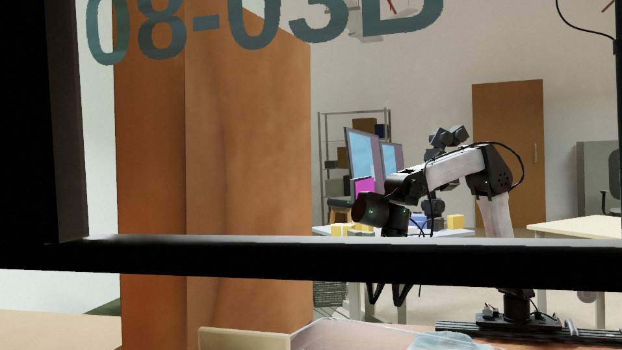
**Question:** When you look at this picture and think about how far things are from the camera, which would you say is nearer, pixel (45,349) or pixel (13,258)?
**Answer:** pixel (13,258)

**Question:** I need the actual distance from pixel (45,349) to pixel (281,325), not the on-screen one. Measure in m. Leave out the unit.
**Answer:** 0.644

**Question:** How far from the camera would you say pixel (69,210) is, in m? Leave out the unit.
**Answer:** 0.620

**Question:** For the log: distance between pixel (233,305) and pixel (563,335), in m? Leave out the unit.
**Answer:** 0.798

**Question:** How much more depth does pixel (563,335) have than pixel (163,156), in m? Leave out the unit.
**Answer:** 0.429

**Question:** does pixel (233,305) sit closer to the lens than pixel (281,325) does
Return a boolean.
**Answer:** True

